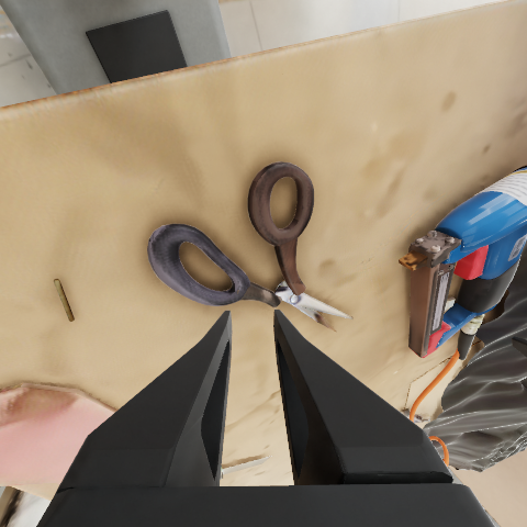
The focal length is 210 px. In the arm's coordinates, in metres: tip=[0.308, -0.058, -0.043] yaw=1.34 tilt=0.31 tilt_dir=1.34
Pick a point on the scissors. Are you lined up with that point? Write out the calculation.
Scissors: pixel (165, 270)
Going straight down, the gripper lands at: (235, 282)
Offset right in the picture ~ -0.042 m
Offset up in the picture ~ 0.019 m
Picture right, in the arm's axes = (cos(yaw), sin(yaw)) = (cos(1.34), sin(1.34)) = (0.229, 0.973)
Picture up, in the arm's axes = (-sin(yaw), cos(yaw)) = (-0.973, 0.229)
Move = offset right * picture right + offset up * picture up = -0.042 * (0.229, 0.973) + 0.019 * (-0.973, 0.229) = (-0.028, -0.037) m
Target = tip + move = (0.308, -0.058) + (-0.028, -0.037) = (0.280, -0.095) m
Distance to move = sqrt((-0.028)**2 + (-0.037)**2) = 0.046 m
Lined up (within 0.02 m)? 0.046 >= 0.02, so no
